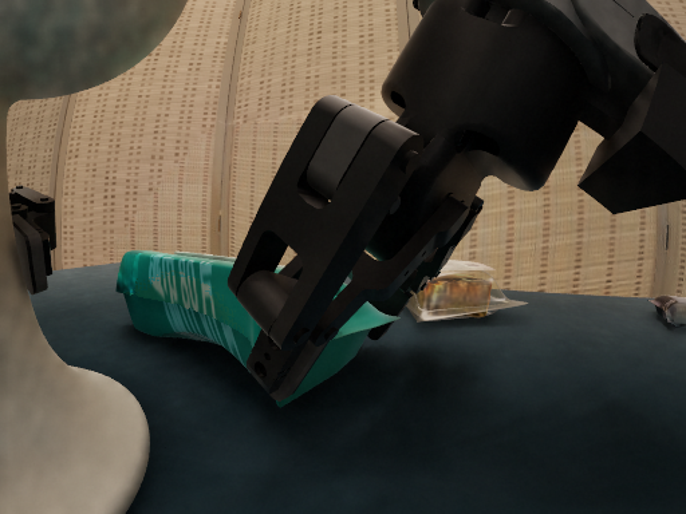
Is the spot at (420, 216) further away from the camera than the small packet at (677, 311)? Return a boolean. False
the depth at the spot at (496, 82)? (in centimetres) 6.8 cm
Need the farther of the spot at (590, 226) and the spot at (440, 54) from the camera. The spot at (590, 226)
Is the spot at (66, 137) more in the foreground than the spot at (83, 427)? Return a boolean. False
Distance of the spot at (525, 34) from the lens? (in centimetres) 6.0 cm
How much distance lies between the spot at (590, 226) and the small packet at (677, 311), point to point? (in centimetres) 29.1 cm
